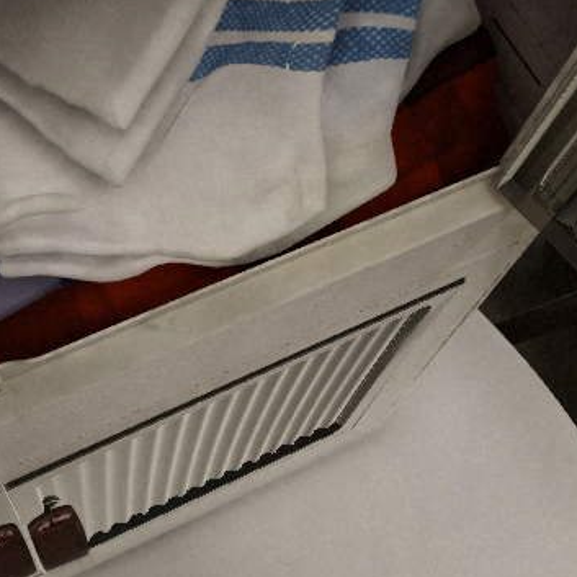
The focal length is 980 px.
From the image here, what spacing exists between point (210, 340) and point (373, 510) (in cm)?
33.5

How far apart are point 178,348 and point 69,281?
0.049m

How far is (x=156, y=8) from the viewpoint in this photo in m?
0.266

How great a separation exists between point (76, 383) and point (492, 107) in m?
0.190

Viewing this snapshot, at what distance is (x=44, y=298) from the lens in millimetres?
320

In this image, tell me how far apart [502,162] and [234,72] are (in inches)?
3.88

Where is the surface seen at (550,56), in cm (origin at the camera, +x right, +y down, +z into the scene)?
(8.9, -7.9, 35.0)

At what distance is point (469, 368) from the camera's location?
0.660 meters

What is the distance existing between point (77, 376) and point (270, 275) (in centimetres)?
7.0

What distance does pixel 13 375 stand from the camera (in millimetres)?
283

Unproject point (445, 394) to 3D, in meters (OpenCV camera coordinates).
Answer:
(0.103, 0.070, 0.649)

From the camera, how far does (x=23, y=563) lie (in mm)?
404

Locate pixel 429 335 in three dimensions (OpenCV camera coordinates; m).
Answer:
(0.065, 0.022, 0.461)

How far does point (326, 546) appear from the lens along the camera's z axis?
1.948 feet

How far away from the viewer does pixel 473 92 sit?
37.4 centimetres

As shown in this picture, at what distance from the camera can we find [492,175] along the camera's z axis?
34.3cm

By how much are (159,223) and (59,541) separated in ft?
0.565

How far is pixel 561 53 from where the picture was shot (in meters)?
0.346
